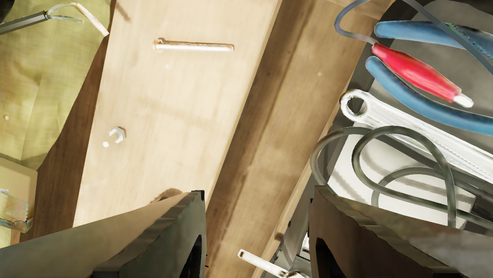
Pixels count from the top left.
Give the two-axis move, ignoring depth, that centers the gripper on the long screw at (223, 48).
17 mm left / 8 mm up
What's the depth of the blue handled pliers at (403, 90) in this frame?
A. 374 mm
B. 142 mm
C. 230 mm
C.
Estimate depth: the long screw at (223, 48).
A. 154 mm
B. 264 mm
B.
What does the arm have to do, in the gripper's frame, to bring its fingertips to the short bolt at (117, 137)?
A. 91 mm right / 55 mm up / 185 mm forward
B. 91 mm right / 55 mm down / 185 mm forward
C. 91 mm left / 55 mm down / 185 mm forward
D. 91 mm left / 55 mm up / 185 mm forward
C.
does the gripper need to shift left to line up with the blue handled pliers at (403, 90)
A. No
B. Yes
A.
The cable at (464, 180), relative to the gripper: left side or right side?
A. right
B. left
A.
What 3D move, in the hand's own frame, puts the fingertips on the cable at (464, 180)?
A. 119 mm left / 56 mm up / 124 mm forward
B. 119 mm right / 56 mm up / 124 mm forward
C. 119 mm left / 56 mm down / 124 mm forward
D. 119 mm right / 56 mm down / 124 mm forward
D.
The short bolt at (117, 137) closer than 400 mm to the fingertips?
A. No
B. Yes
B.
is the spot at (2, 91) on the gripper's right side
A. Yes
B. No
B.
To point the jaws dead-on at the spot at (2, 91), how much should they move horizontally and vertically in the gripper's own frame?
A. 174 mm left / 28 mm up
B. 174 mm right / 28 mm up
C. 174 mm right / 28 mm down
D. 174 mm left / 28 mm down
D.
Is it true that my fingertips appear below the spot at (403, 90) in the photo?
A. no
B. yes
B.
